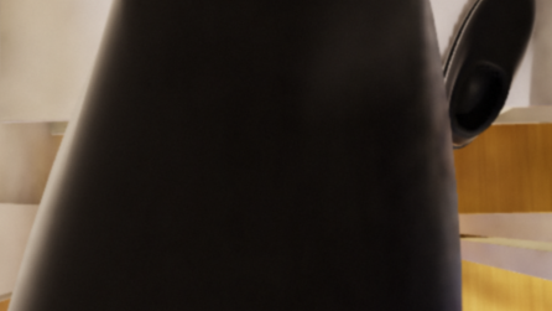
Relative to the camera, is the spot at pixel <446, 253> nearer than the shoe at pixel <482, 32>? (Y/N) Y.
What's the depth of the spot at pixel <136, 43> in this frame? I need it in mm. 140
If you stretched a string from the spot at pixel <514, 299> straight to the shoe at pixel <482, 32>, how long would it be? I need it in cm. 65.1
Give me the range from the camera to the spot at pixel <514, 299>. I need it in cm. 135.6
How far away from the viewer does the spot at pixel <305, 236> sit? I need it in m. 0.121
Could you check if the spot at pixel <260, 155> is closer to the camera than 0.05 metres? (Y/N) N.
